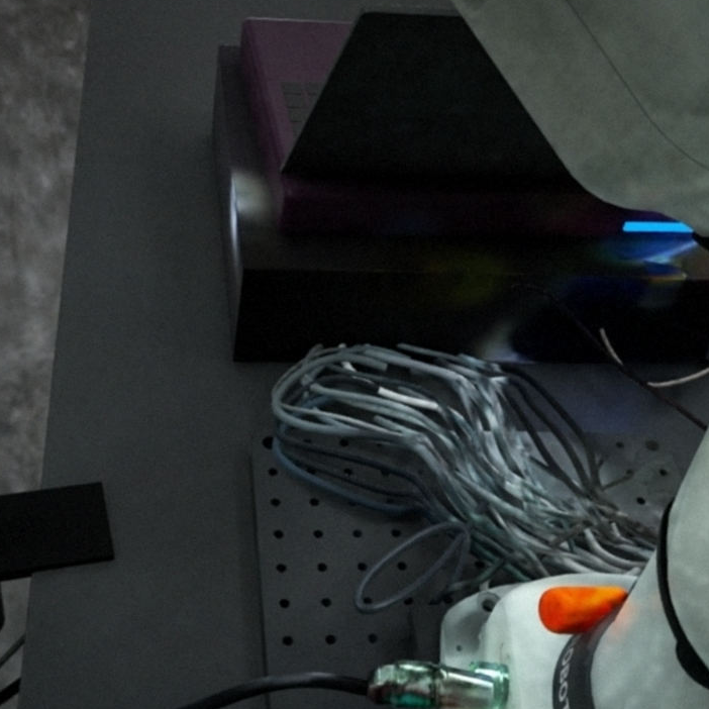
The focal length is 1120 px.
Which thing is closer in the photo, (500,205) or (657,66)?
(657,66)

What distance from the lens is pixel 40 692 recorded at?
2.056 feet

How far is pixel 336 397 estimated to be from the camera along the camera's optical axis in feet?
2.56

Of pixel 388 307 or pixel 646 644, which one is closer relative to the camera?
pixel 646 644

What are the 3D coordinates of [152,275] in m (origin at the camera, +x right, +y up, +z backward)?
(-0.160, 0.063, -0.887)

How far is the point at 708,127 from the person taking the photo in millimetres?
289

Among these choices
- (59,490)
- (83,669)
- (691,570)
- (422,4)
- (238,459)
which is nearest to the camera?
(691,570)

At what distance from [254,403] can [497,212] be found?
0.739 feet

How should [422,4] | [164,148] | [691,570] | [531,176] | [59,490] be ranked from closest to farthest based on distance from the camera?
[691,570], [59,490], [531,176], [164,148], [422,4]

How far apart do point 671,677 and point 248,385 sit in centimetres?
46.6

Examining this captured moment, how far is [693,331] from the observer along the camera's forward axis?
880 millimetres

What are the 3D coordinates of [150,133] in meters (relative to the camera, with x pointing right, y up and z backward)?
(-0.186, 0.202, -1.023)

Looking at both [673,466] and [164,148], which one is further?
[164,148]

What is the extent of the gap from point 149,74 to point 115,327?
0.36m

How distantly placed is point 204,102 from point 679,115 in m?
0.84

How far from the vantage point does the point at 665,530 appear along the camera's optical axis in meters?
0.39

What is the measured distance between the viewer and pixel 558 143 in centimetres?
32.8

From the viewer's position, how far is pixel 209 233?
934mm

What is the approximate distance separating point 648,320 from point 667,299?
2.4 cm

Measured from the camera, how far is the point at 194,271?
89.8 cm

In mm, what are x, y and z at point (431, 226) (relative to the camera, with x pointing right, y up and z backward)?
(56, 93, -813)

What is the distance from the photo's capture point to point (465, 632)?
2.089ft

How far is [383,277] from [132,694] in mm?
327
